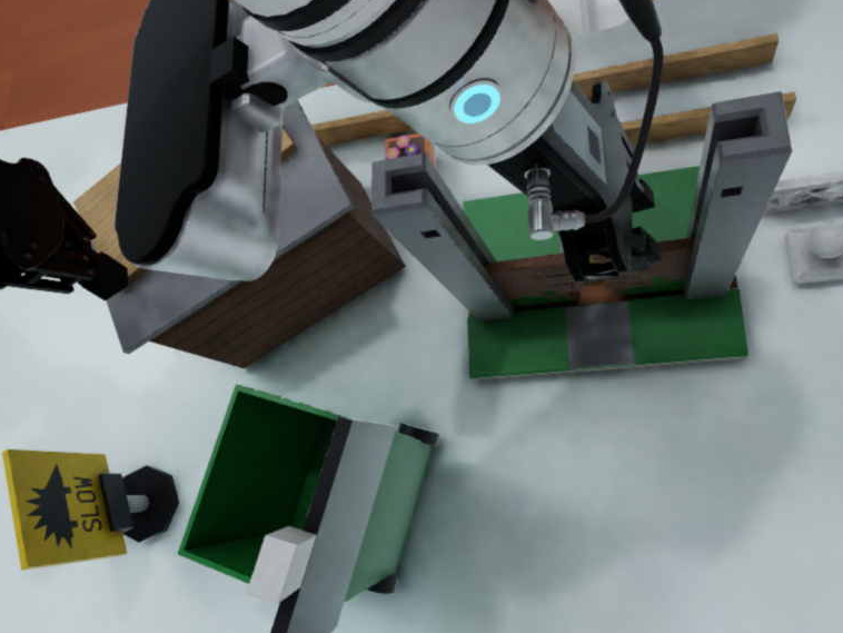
Give your best guess for how wide the sign near <62, 480> is.
[A] 3.5cm
[B] 6.7cm
B
Determine the physical width of the sign stand.
[A] 5.4cm
[B] 11.4cm
A
Which is nearest the camera out of the sign near <62, 480> and the bin?
[A] the sign
[B] the bin
B
